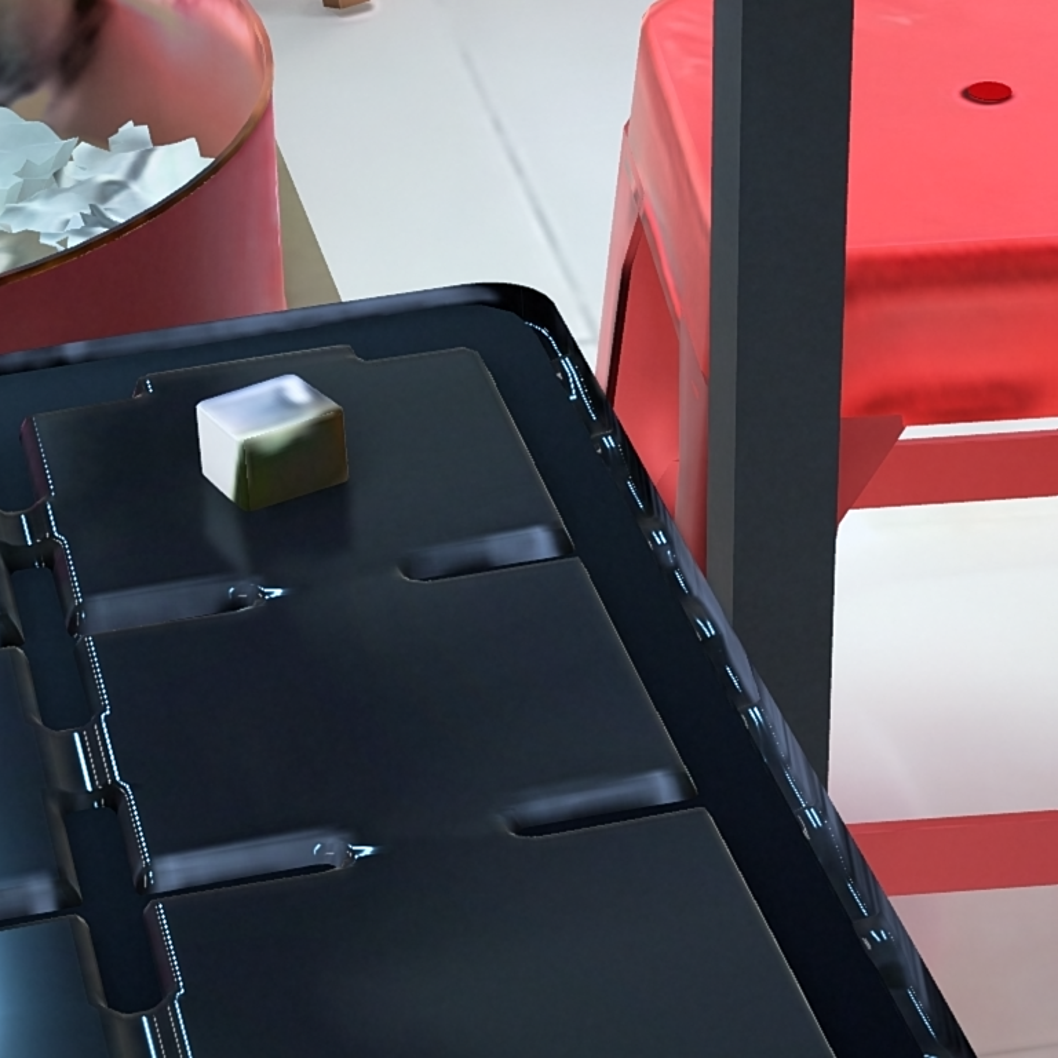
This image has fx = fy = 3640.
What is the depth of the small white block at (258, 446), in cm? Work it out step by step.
Actual size ≈ 2.9 cm
Edges: (202, 464), (344, 419)
Size in the image = √((344 − 202)² + (464 − 419)²) = 149 px
Depth = focal length × actual size ÷ size in the image = 3640 × 2.9 ÷ 149 = 70.8 cm
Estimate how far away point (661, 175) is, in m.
1.718
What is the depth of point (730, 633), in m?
0.637
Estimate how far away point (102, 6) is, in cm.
108.9
